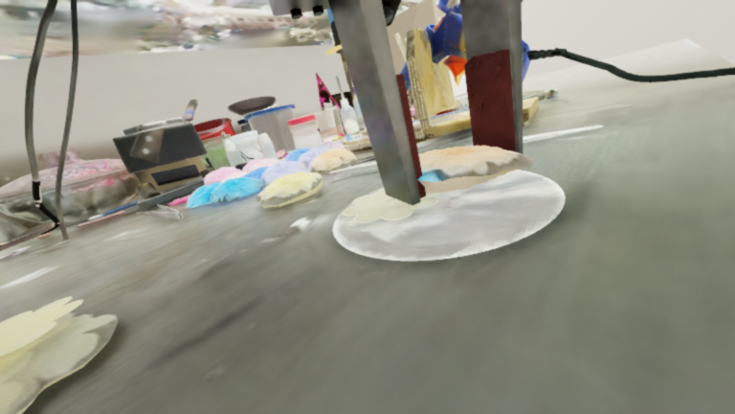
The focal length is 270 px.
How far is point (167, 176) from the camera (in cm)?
35.5
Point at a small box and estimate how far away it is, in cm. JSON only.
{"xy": [182, 172], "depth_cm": 36.5}
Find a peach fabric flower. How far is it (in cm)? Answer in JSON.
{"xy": [447, 162], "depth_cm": 9.6}
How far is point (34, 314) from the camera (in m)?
0.090
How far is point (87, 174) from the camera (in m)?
0.382
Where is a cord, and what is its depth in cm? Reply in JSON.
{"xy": [61, 159], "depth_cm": 23.9}
